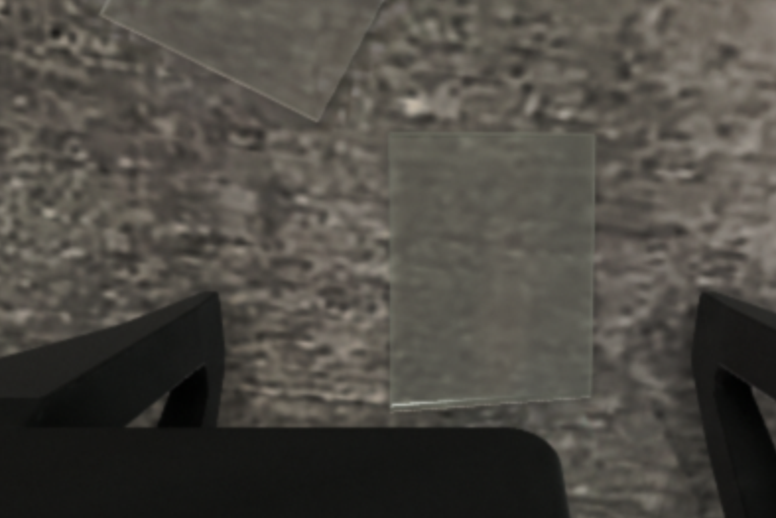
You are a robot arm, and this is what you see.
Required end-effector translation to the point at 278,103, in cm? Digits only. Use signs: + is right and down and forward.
[-3, -3, 2]
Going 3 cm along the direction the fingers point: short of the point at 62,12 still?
no
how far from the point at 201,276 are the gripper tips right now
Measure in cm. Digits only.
5
